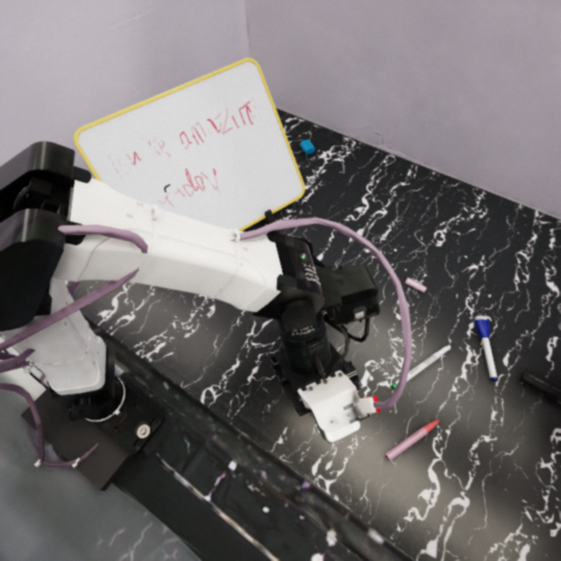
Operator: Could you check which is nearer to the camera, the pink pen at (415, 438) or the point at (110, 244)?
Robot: The point at (110, 244)
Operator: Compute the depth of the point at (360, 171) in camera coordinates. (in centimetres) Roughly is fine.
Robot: About 88cm
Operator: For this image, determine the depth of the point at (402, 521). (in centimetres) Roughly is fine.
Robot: About 53cm
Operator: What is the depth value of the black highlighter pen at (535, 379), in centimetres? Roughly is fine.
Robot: About 61cm
